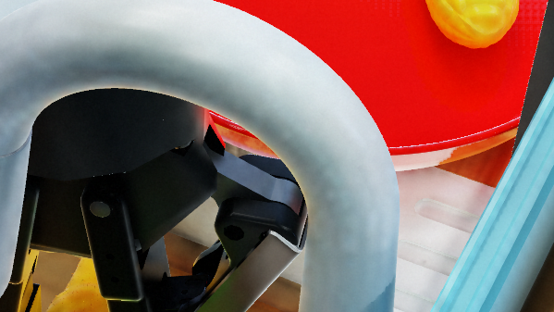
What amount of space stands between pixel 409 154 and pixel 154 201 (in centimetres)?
9.7

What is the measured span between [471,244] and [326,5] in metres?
0.290

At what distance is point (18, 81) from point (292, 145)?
56 millimetres

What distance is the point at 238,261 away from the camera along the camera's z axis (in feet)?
2.030

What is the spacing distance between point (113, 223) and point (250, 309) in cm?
16.7

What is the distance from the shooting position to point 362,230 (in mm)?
449

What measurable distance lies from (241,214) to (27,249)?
6.4cm

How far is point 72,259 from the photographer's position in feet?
2.566

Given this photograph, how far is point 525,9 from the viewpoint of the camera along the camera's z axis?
0.739 m

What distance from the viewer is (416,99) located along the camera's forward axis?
70.9 centimetres

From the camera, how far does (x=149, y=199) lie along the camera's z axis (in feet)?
1.997

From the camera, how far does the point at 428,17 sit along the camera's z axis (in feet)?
2.407

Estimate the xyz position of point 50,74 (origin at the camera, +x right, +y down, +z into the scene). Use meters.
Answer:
(-0.045, -0.016, 0.436)

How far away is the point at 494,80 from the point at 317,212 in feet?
0.908

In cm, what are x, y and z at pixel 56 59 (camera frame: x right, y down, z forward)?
(-4.3, -1.9, 43.3)

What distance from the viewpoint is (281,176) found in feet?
2.036

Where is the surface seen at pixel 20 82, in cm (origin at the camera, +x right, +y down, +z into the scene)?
(-5.1, -1.4, 44.0)

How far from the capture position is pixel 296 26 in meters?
0.728
